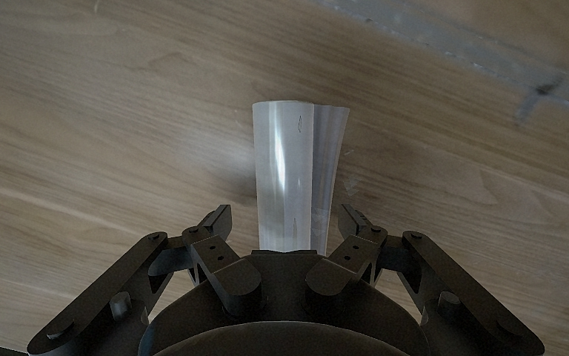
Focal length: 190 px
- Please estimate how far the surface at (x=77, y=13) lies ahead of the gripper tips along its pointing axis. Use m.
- 0.023 metres
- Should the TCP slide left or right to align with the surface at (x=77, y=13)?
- Left
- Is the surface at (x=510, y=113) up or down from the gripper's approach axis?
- Up
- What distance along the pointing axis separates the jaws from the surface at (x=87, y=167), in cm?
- 2.5 centimetres
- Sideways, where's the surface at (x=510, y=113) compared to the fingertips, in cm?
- Right 19.0 centimetres
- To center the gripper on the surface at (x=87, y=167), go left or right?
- Left
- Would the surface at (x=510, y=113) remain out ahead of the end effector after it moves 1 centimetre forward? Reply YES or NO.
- YES
